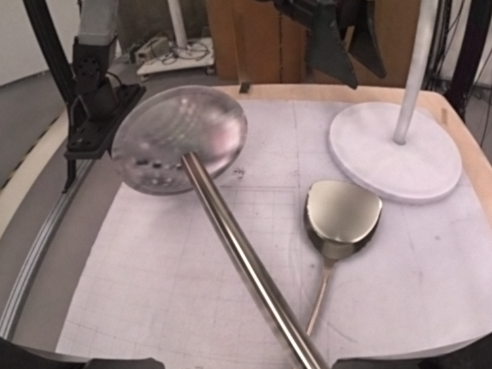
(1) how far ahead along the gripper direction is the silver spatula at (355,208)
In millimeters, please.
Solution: roughly 194 mm
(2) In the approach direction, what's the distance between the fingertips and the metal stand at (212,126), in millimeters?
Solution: roughly 193 mm
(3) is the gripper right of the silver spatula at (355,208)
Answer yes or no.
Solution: no
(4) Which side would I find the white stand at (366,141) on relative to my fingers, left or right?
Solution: right
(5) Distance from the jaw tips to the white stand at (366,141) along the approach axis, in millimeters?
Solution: roughly 287 mm
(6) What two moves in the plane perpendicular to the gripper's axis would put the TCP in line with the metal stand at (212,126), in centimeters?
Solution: 3.2 cm left / 9.5 cm up
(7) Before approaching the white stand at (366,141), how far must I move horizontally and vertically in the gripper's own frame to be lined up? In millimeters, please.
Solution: 172 mm right / 84 mm up
